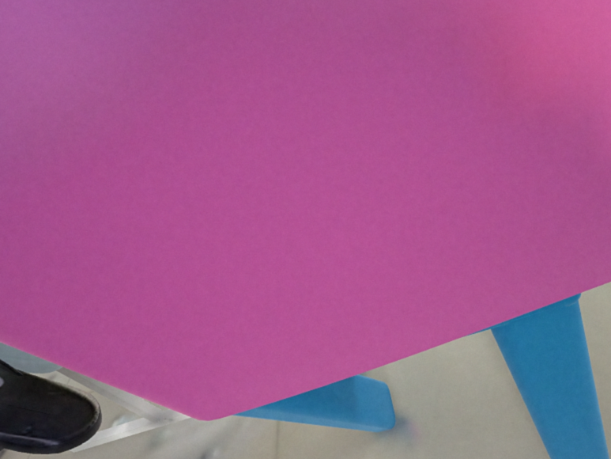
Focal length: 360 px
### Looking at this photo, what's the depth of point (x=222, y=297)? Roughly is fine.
Looks like 0.15 meters.

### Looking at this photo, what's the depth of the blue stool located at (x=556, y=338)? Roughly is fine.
Looks like 0.21 meters.

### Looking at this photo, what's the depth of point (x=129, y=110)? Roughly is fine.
Looks like 0.10 meters.

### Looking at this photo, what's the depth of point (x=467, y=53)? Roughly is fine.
Looks like 0.10 meters.

